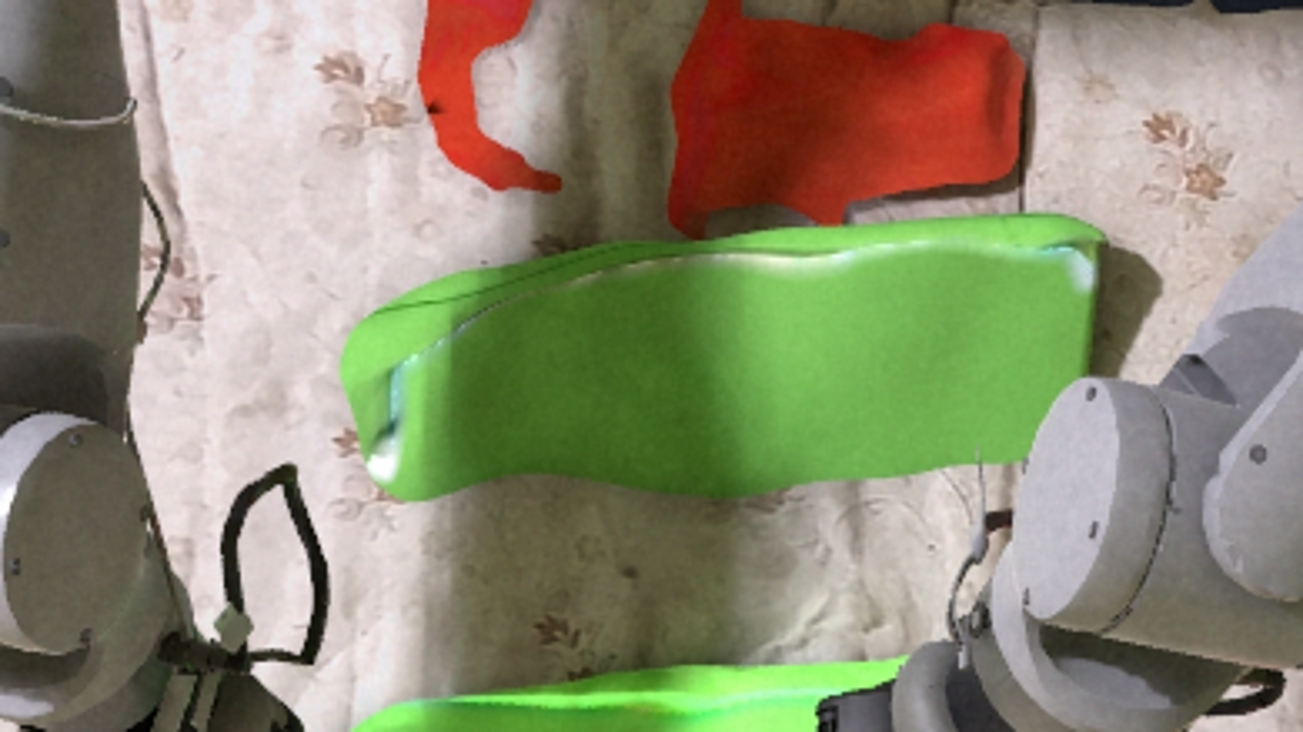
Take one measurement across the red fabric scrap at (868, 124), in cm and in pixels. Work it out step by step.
Physical size ≈ 13.5 cm
Edge pixels: (674, 119), (1018, 129)
Apparent size = √((1018 − 674)² + (129 − 119)²) = 344 px
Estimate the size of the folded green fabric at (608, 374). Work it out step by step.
Physical size ≈ 28.9 cm
Edge pixels: (348, 396), (1092, 335)
Apparent size = √((1092 − 348)² + (396 − 335)²) = 746 px
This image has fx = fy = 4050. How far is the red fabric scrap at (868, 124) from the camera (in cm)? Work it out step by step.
Depth = focal length × physical size / apparent size = 4050 × 13.5 / 344 = 158.9 cm
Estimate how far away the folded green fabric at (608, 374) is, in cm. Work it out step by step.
Depth = focal length × physical size / apparent size = 4050 × 28.9 / 746 = 156.9 cm
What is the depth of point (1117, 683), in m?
1.264
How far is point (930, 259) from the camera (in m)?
1.545
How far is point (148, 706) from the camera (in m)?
1.364
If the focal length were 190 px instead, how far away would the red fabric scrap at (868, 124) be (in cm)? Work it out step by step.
Depth = focal length × physical size / apparent size = 190 × 13.5 / 344 = 7.5 cm
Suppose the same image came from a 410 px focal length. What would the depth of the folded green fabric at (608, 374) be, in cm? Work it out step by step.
Depth = focal length × physical size / apparent size = 410 × 28.9 / 746 = 15.9 cm
